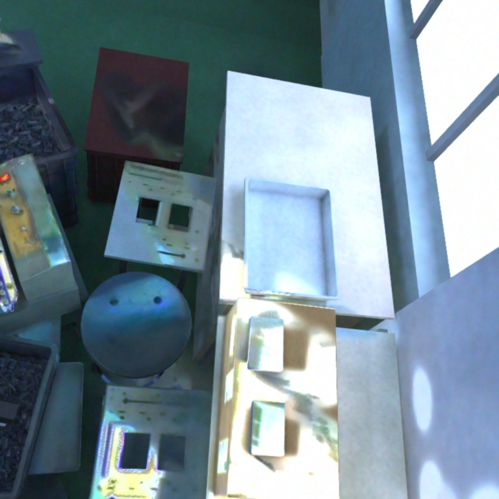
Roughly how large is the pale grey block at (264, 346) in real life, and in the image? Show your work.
True size ≈ 13.9 cm
Edge pixels: (264, 371), (266, 317)
Size in the image = √((266 − 264)² + (371 − 317)²) = 54 px
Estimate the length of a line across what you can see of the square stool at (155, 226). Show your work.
True size ≈ 32.4 cm
Edge pixels: (112, 218), (208, 237)
Size in the image = √((208 − 112)² + (237 − 218)²) = 98 px
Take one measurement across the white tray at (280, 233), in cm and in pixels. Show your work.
True size ≈ 30.2 cm
Edge pixels: (243, 238), (335, 238)
Size in the image = 335 − 243 = 92 px
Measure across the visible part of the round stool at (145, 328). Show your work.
True size ≈ 33.4 cm
Edge pixels: (80, 324), (190, 332)
Size in the image = √((190 − 80)² + (332 − 324)²) = 110 px
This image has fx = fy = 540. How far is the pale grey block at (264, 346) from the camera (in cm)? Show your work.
Depth = focal length × true size / size in the image = 540 × 13.9 / 54 = 139.0 cm
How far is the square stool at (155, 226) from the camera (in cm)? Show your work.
Depth = focal length × true size / size in the image = 540 × 32.4 / 98 = 178.5 cm
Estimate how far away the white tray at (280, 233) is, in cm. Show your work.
Depth = focal length × true size / size in the image = 540 × 30.2 / 92 = 177.3 cm
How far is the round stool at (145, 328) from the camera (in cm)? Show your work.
Depth = focal length × true size / size in the image = 540 × 33.4 / 110 = 164.0 cm
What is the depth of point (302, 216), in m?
1.803
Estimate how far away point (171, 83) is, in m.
2.289
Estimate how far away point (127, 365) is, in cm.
161.9
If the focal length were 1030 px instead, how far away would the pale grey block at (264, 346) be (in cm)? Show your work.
Depth = focal length × true size / size in the image = 1030 × 13.9 / 54 = 265.1 cm
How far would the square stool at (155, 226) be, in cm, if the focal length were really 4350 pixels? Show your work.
Depth = focal length × true size / size in the image = 4350 × 32.4 / 98 = 1438.2 cm
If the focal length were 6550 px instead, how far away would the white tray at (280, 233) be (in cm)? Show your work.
Depth = focal length × true size / size in the image = 6550 × 30.2 / 92 = 2150.1 cm
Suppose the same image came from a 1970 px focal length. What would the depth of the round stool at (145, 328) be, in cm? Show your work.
Depth = focal length × true size / size in the image = 1970 × 33.4 / 110 = 598.2 cm
